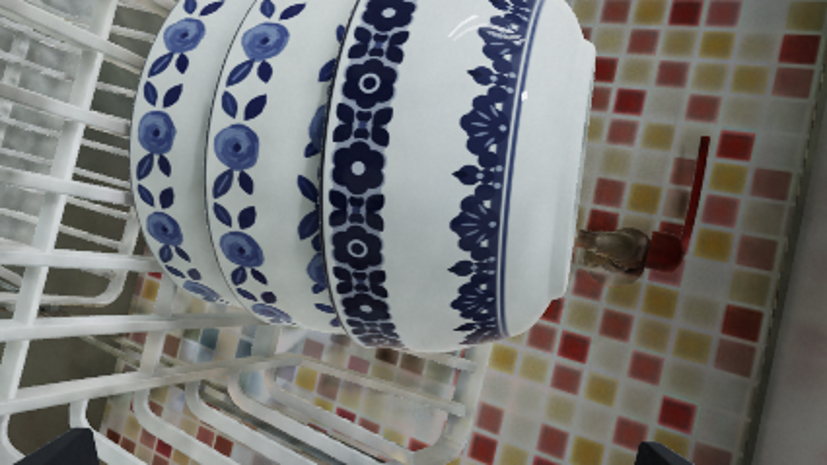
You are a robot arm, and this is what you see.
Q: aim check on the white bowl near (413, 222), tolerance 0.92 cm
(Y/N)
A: N
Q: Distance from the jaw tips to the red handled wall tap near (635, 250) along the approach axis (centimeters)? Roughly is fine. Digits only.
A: 28
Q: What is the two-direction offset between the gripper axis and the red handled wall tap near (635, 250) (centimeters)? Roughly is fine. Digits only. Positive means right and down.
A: (18, 10)
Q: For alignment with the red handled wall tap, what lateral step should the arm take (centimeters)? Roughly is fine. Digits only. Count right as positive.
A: 18
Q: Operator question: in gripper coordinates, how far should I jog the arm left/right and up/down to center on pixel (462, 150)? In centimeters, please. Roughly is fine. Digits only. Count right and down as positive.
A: (3, -3)
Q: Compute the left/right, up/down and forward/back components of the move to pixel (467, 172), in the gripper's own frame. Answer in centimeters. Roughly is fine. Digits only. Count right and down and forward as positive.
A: (3, -3, 7)
